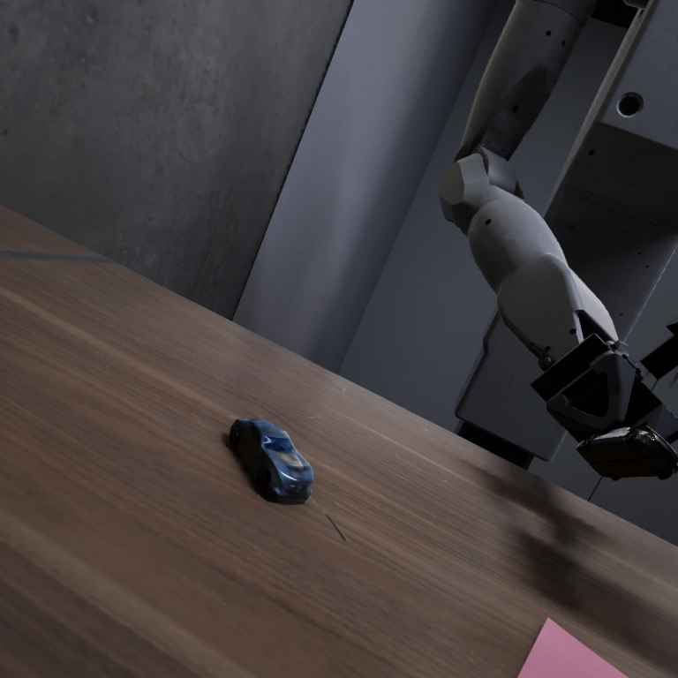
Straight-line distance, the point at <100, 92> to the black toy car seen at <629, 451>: 820 mm.
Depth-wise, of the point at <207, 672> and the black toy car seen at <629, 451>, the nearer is the point at <207, 672>.
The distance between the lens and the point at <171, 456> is 287 mm.
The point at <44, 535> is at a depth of 200 mm.
